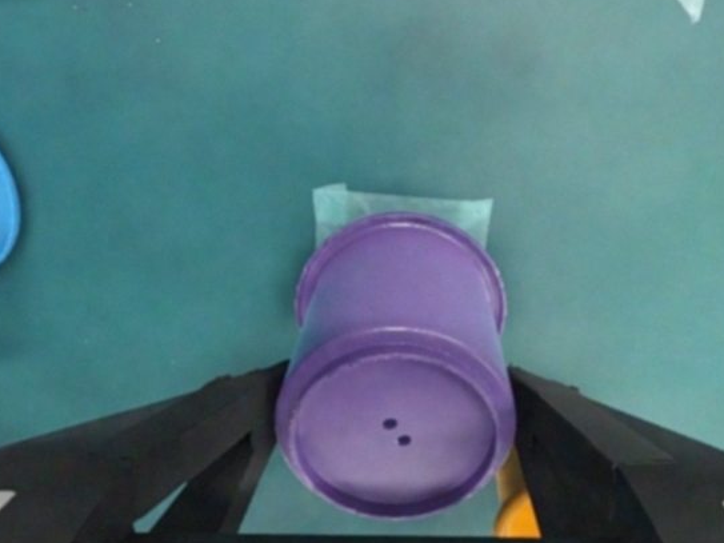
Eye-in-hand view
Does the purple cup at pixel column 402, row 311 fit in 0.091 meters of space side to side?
yep

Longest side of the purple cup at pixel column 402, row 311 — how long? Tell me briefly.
0.095 meters.

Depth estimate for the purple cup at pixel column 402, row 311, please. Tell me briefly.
0.125 meters or so.

